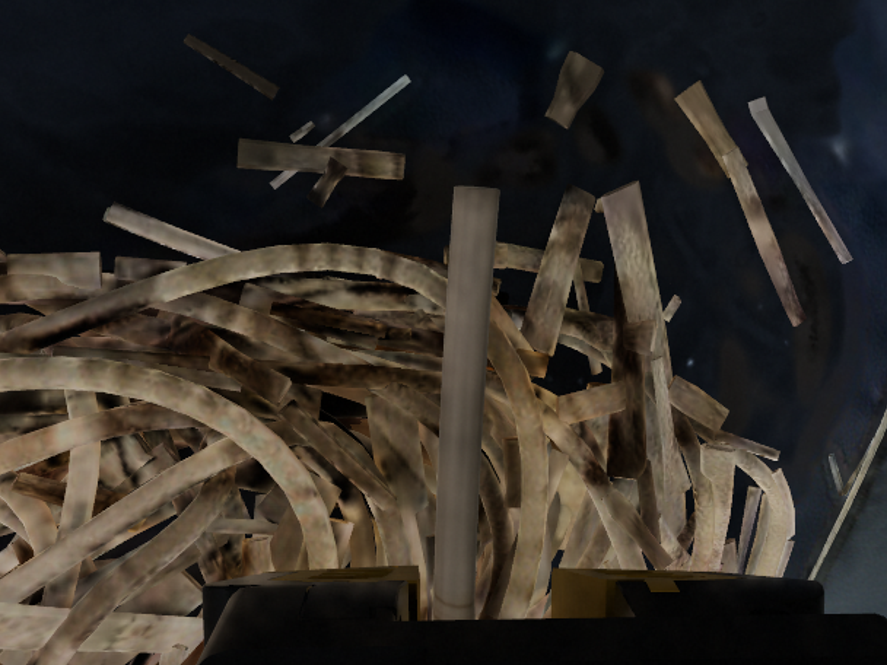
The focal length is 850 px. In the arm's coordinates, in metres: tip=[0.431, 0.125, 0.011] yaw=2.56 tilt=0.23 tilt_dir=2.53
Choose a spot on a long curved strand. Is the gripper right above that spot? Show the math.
Long curved strand: at (457, 578)
Spot straight below the gripper: (406, 486)
Error right in the image ≈ 0.005 m
Error up in the image ≈ -0.012 m
Image right, in the arm's axes = (cos(yaw), sin(yaw)) = (cos(2.56), sin(2.56)) = (-0.836, 0.549)
Image up, in the arm's axes = (-sin(yaw), cos(yaw)) = (-0.549, -0.836)
Move = error right · image right + error up · image up = 0.005 · (-0.836, 0.549) + (-0.012) · (-0.549, -0.836) = (0.002, 0.013) m
New position = tip + move = (0.431, 0.125) + (0.002, 0.013) = (0.433, 0.138) m
Distance to move = √(0.002² + 0.013²) = 0.013 m
Lined up (within 0.02 m)? 0.013 < 0.02, so yes
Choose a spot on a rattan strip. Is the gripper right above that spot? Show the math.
Rattan strip: at (28, 333)
Spot straight below the gripper: (406, 486)
Error right in the image ≈ -0.091 m
Error up in the image ≈ 0.051 m
Image right, in the arm's axes = (cos(yaw), sin(yaw)) = (cos(2.56), sin(2.56)) = (-0.836, 0.549)
Image up, in the arm's axes = (-sin(yaw), cos(yaw)) = (-0.549, -0.836)
Move = error right · image right + error up · image up = -0.091 · (-0.836, 0.549) + 0.051 · (-0.549, -0.836) = (0.048, -0.093) m
New position = tip + move = (0.431, 0.125) + (0.048, -0.093) = (0.479, 0.032) m
Distance to move = √(0.048² + (-0.093)²) = 0.105 m
Lined up (within 0.02 m)? 0.105 ≥ 0.02, so no
